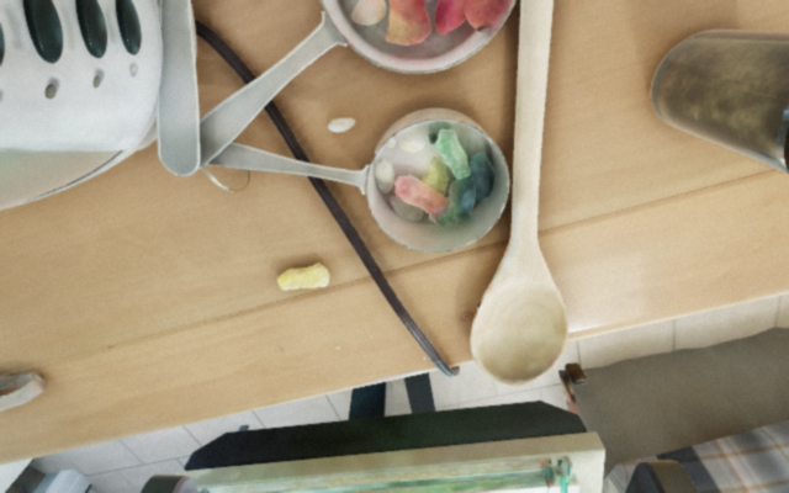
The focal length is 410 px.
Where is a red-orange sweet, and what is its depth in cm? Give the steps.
Pixel: (411, 194)
Opposite edges: (395, 180), (438, 207)
Size in pixels = sqrt((438 - 395)^2 + (207 - 180)^2) = 51 px
Actual size: about 2.5 cm
Depth = focal length * actual size / size in pixels = 410 * 2.5 / 51 = 20.1 cm
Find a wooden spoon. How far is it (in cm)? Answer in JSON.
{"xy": [511, 321], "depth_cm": 23.5}
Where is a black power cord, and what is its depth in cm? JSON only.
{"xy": [344, 227], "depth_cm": 19.9}
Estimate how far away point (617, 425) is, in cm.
126.7
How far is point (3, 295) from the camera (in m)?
0.246
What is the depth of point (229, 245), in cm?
22.6
